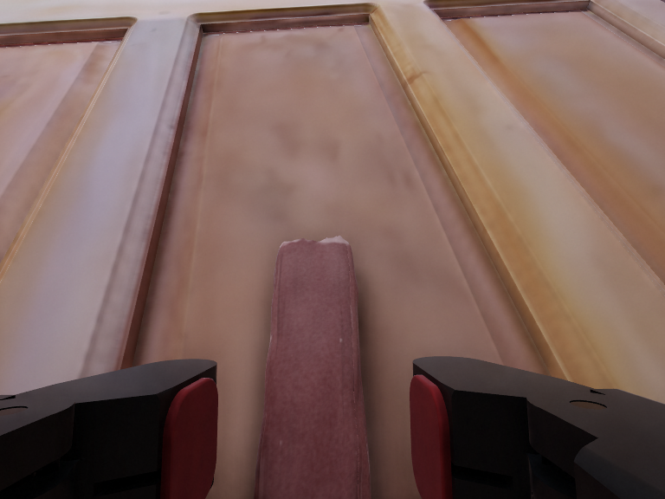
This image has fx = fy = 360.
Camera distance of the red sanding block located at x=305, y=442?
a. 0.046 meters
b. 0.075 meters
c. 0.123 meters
c
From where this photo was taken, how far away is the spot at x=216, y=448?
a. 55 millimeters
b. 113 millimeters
b
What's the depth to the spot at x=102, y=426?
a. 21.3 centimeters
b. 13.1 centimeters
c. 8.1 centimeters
c
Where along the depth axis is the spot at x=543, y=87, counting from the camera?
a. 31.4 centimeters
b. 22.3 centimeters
a
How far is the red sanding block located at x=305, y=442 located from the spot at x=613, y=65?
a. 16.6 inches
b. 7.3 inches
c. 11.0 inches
a
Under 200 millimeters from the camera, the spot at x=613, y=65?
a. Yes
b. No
b
